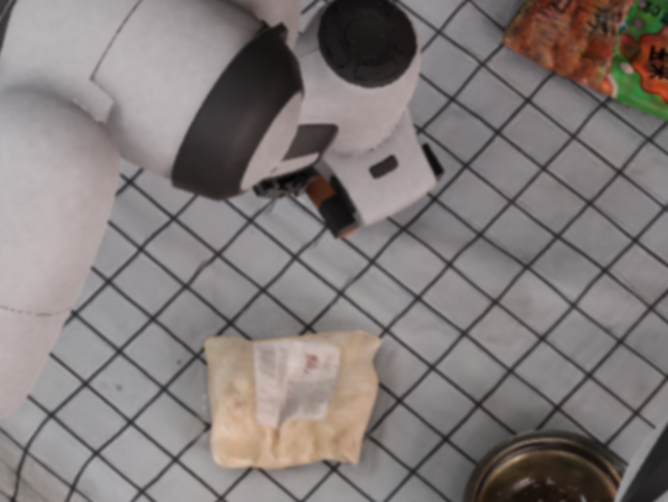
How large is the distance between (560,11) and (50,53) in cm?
92.0

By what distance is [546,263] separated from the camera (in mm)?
2877

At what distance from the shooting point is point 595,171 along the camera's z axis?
291.4 centimetres

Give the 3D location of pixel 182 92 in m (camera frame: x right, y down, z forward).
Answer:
(-0.087, -0.091, 2.101)

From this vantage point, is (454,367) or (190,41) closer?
(190,41)

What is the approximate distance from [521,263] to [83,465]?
1.250 ft

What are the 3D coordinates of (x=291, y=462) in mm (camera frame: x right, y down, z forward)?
(-33, 161, 2793)

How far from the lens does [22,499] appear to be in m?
2.872

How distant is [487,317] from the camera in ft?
9.384

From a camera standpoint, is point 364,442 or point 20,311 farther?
point 364,442

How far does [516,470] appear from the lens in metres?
2.782

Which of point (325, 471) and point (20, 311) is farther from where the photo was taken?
point (325, 471)

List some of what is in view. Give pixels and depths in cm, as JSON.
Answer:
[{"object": "steel bowl", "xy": [494, 481], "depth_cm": 277.2}, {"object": "beige bag", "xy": [305, 417], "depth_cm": 279.2}]

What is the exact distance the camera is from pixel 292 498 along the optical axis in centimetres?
279.2

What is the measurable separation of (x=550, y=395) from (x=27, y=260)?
2.751 feet

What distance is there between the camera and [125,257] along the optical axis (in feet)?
9.446

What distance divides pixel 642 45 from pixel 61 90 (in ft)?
3.065

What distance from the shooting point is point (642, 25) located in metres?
2.948
